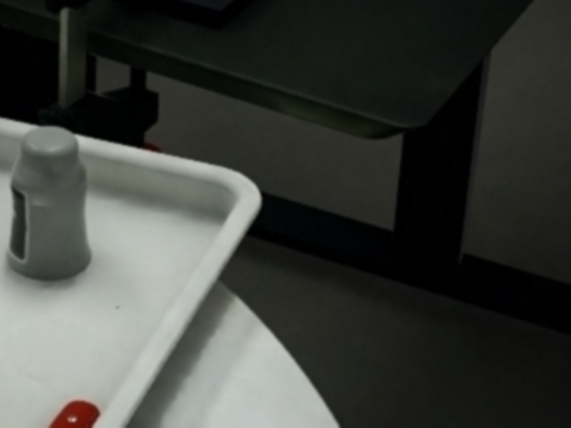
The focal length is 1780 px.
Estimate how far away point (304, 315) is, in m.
2.10
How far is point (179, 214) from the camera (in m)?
0.94
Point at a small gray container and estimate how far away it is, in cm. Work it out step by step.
Position in the image: (39, 206)
Endpoints: (48, 126), (48, 280)
Size in pixels = 280 - 126 = 154 px
Real size ~ 7.8 cm
Distance from the camera = focal length * real size / size in pixels = 1780 * 7.8 / 154 = 90.2 cm
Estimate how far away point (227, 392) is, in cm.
82.4
